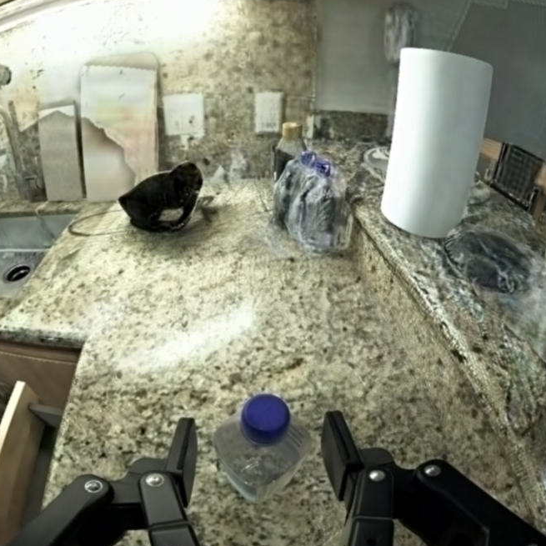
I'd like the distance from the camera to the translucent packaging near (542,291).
Approx. 28.5cm

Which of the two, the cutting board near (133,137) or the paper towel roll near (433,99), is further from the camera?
The cutting board

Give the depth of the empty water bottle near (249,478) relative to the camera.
Approx. 17.7cm

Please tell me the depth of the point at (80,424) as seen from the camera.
Approx. 29.7cm

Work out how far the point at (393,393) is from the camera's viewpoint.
Approx. 37.1cm

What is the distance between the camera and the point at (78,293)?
Approx. 47.4cm

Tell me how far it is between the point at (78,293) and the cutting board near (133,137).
Approx. 46.4cm

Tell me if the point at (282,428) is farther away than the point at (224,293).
No

